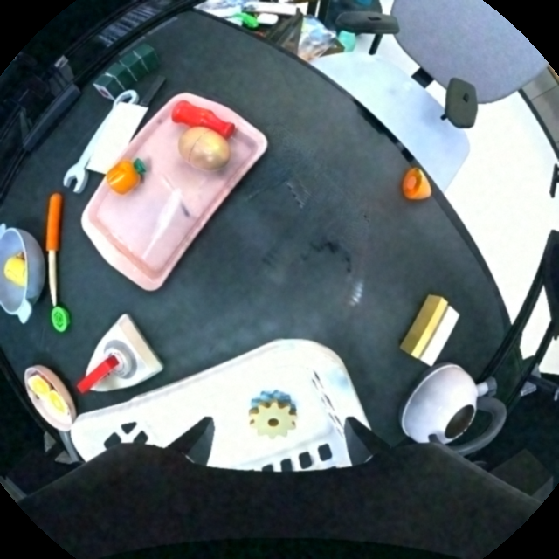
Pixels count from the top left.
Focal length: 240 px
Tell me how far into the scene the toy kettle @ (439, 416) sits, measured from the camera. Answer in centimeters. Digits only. 20.7
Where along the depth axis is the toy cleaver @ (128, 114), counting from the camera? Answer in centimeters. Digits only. 21.4
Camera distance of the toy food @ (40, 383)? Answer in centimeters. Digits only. 21.2
